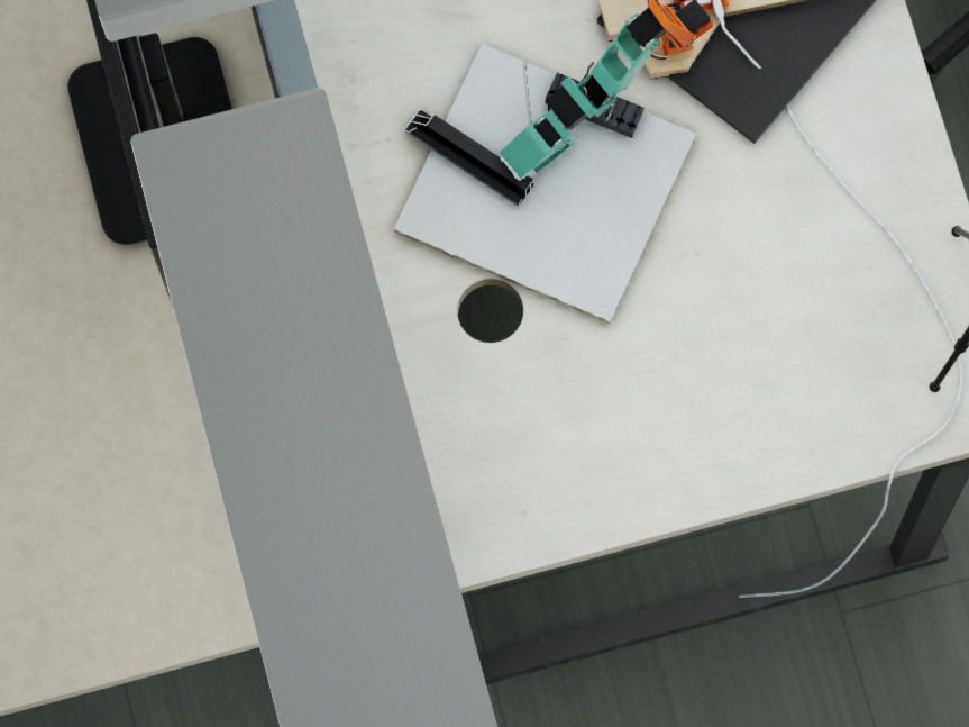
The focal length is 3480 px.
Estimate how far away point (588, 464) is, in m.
4.201
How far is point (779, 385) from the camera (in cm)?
422.6
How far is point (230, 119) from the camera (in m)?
2.250
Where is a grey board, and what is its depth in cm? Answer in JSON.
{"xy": [629, 181], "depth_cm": 427.2}
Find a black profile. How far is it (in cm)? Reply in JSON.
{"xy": [512, 189], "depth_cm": 426.6}
